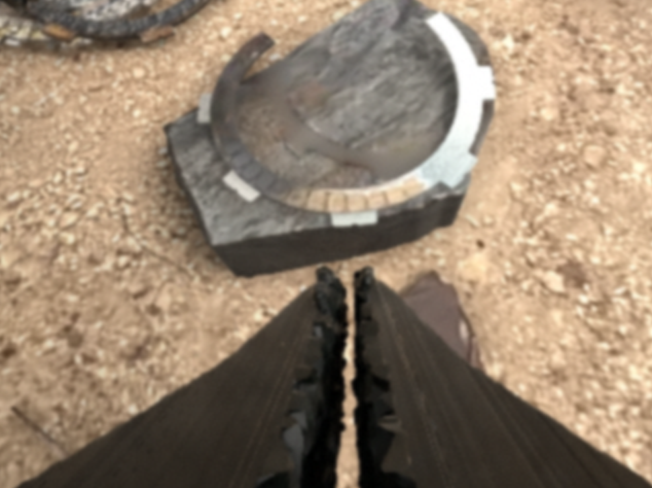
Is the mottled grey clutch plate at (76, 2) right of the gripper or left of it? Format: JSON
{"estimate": "left"}
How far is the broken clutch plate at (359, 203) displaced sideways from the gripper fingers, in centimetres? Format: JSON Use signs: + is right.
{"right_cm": 0.2}
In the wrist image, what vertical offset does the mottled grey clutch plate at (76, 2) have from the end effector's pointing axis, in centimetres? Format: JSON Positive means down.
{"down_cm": -3.5}
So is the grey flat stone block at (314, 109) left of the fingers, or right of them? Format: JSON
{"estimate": "left"}
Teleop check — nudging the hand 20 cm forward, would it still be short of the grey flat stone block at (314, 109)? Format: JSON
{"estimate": false}
